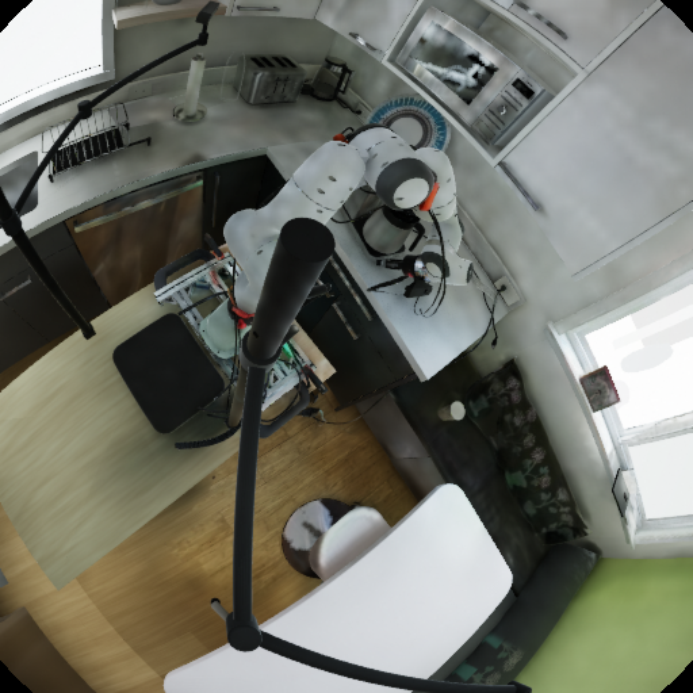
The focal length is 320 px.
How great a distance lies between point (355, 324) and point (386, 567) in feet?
3.091

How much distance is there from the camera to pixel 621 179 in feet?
1.683

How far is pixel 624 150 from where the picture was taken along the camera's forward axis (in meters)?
0.468

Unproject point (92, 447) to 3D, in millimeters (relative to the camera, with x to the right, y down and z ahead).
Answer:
(-728, 289, 691)

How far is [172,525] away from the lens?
4.308ft

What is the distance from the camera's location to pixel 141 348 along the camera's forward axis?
2.621 feet

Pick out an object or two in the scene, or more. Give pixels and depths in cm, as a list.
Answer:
- black rounded square (148, 368): 79.0 cm
- silver toaster (260, 80): 108.9 cm
- silver microwave (496, 77): 62.0 cm
- dark grey cushion (538, 582): 130.9 cm
- dish rack (103, 145): 83.4 cm

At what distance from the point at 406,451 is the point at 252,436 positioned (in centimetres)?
153.2

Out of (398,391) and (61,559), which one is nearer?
(61,559)

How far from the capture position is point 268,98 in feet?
3.960

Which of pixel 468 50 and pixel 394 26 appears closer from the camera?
pixel 468 50

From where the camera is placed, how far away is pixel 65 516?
0.581 meters

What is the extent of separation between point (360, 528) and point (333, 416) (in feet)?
2.591

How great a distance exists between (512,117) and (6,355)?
235.8 cm

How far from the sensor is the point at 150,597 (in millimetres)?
1108

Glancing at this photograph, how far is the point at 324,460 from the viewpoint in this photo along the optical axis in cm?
173.9

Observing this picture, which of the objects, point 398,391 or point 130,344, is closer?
point 130,344

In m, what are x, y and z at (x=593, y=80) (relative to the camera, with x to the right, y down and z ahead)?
(0.604, -0.651, 0.423)
